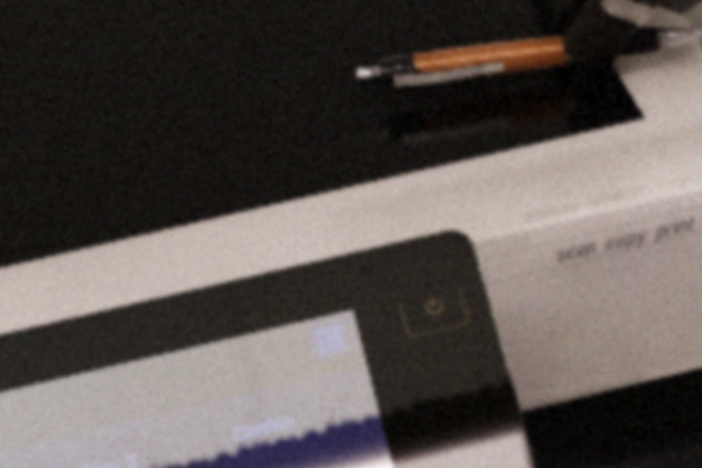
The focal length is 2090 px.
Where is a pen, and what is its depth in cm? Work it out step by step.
Pixel: (472, 61)
Edge pixels: (358, 76), (564, 49)
Span in the image = √((564 - 358)² + (76 - 49)²) = 208 px
Real span ≈ 8.3 cm
Depth = focal length · real span / span in the image = 2090 · 8.3 / 208 = 83.4 cm
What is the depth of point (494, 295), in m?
0.783
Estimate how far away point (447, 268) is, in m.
0.703
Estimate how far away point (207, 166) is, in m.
0.830
